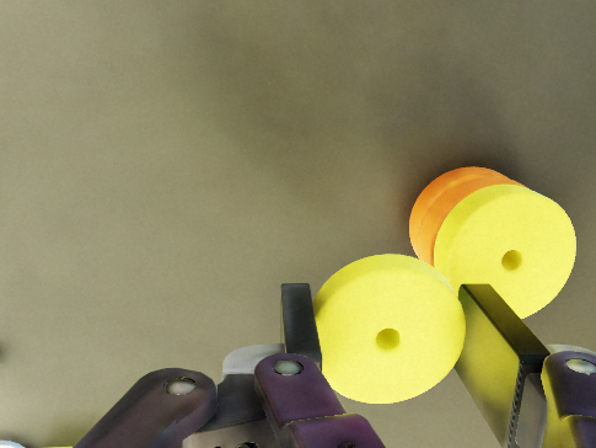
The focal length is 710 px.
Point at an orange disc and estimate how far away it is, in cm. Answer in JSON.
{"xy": [458, 174], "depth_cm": 19.9}
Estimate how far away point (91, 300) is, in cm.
22.1
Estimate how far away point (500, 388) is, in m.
0.142
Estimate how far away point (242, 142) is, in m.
0.203
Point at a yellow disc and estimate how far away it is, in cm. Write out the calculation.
Pixel: (395, 336)
Endpoints: (381, 254), (401, 401)
Span in the image = sqrt((401 - 381)^2 + (401 - 254)^2) = 148 px
Real span ≈ 3.5 cm
Distance = focal length * real span / span in the image = 710 * 3.5 / 148 = 16.8 cm
